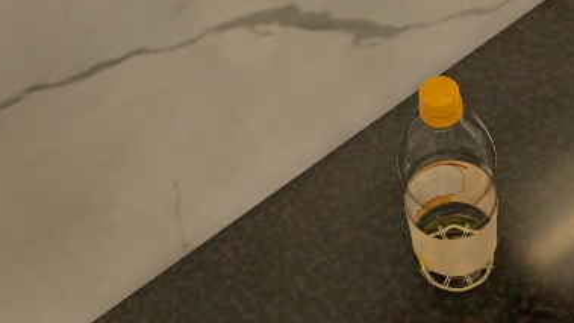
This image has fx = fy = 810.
Question: Which object has the greater depth, the clear plastic bottle near (450, 252) or the yellow bottle cap near (432, 96)?
Answer: the clear plastic bottle

Question: What distance is there between the clear plastic bottle near (450, 252) and the yellow bottle cap near (432, 96)?
Answer: 185 mm

Question: distance from the point at (423, 87) to the point at (468, 249)?
Answer: 188 mm

Question: Work out how far the point at (423, 87) is from the camera's viewpoint.
Answer: 593 mm

Question: I'd like the distance from the camera to the point at (439, 254).
Answer: 724 mm

Question: I want to know how far the point at (442, 120) is from the camera.
Answer: 591 mm

Question: How much distance lies between the point at (439, 254) and the point at (442, 120), point to point?
Answer: 175 mm

